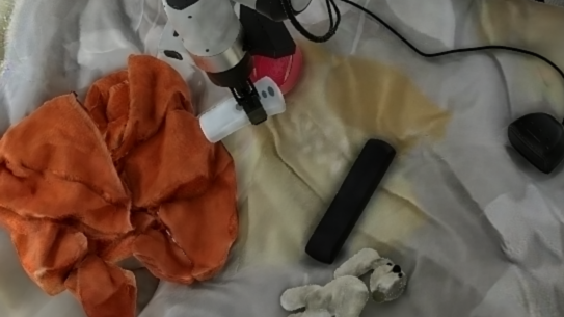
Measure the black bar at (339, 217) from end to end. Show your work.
True size ≈ 21.4 cm
Edges: (315, 259), (385, 141)
Size in pixels = √((385 - 315)² + (259 - 141)²) = 137 px
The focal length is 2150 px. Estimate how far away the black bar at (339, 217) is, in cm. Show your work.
Distance = focal length · true size / size in pixels = 2150 · 21.4 / 137 = 335.8 cm
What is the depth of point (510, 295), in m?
3.144
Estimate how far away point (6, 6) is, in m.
3.582
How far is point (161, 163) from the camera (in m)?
3.367
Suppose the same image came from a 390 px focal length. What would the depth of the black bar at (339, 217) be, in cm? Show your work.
Distance = focal length · true size / size in pixels = 390 · 21.4 / 137 = 60.9 cm
